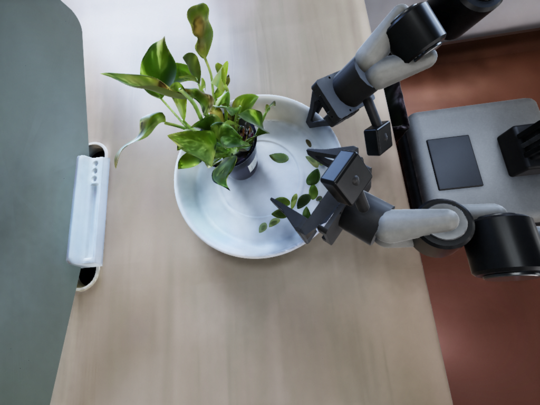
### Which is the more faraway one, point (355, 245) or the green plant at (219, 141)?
point (355, 245)

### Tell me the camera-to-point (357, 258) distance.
45.8 centimeters

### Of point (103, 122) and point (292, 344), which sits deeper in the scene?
point (103, 122)

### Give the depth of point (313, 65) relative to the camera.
56.1 centimeters

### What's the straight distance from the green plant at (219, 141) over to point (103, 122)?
35.0 centimeters

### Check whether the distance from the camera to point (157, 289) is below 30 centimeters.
no

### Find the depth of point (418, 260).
44.6 centimeters

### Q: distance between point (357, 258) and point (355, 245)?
2.2 centimeters

